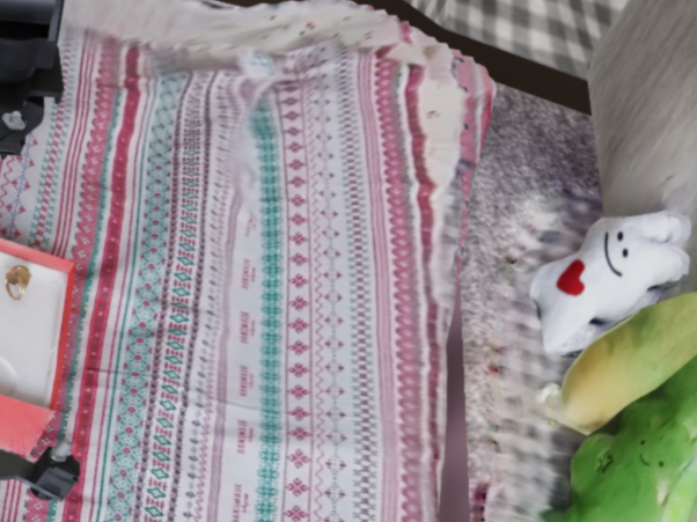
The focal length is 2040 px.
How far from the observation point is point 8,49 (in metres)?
1.63

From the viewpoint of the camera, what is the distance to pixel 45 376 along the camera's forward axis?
1.71 metres

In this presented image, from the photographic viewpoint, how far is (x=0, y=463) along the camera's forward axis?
1.42 meters

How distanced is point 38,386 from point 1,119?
0.23m

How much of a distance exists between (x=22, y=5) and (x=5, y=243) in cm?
24.6

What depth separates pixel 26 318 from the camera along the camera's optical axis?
5.727 ft

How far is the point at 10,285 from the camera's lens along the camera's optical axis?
1767 mm

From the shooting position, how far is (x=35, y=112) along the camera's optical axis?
1.69 m

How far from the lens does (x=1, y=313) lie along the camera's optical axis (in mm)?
1738

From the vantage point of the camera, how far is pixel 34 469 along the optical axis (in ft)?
4.71

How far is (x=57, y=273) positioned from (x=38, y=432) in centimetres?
17.8

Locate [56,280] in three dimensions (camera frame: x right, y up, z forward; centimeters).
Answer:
(-25.7, -1.7, 179.0)

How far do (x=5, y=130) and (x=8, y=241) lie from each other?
177 millimetres

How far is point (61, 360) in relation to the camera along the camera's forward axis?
5.560ft

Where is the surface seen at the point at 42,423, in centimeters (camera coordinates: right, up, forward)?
(-24.9, -13.2, 165.7)

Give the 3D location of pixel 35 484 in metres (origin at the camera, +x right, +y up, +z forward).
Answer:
(-0.218, -0.156, 1.422)

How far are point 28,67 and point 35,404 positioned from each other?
27.7 centimetres

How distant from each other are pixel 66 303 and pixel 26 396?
109 millimetres
